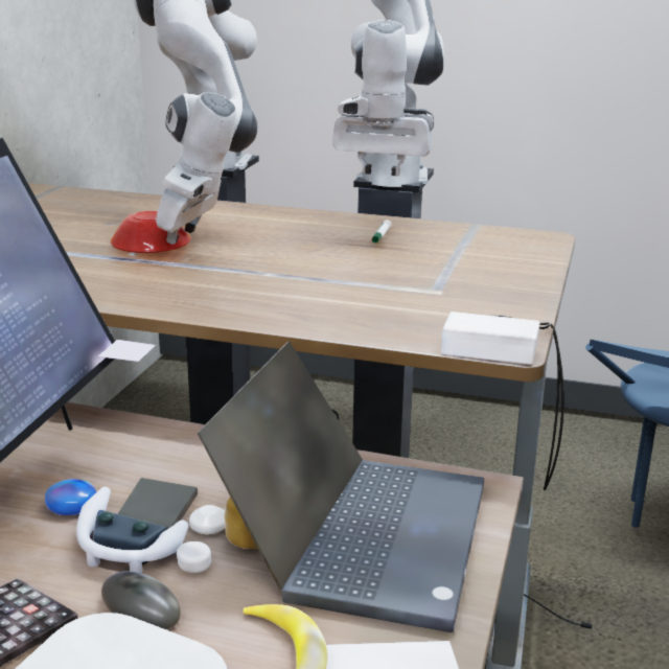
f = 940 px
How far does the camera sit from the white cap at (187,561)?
Somewhere near 120 cm.
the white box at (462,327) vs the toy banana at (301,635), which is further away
Farther: the white box
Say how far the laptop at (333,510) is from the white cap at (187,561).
approx 22 cm
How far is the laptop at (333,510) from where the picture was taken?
Somewhere near 131 cm.
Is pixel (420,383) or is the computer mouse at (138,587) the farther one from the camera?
My answer is pixel (420,383).
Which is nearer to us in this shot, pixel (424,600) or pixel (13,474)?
The closer one is pixel (424,600).
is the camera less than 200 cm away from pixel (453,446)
nope
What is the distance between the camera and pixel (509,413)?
Maybe 317 cm.
